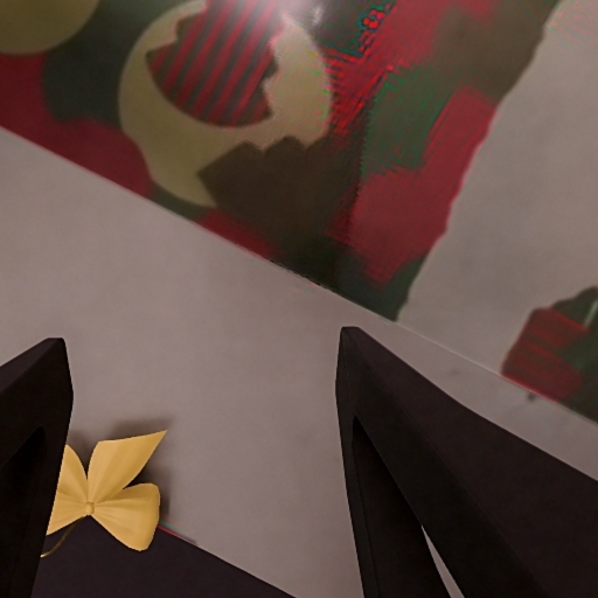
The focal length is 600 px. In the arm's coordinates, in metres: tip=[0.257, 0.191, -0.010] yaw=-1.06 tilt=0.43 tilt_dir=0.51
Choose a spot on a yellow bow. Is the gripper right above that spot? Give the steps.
Yellow bow: at (80, 501)
Spot straight below the gripper: (216, 298)
Gap right in the image ≈ -0.037 m
Gap up in the image ≈ -0.054 m
Image right, in the arm's axes = (cos(yaw), sin(yaw)) = (cos(-1.06), sin(-1.06)) = (0.489, -0.872)
Image up, in the arm's axes = (-sin(yaw), cos(yaw)) = (0.872, 0.489)
Move = gap right * image right + gap up * image up = -0.037 * (0.489, -0.872) + (-0.054) * (0.872, 0.489) = (-0.065, 0.006) m
Goal = tip + move = (0.257, 0.191) + (-0.065, 0.006) = (0.192, 0.197) m
Length of the move = sqrt((-0.065)^2 + 0.006^2) = 0.065 m
Lined up (within 0.02 m)? 0.065 >= 0.02, so no
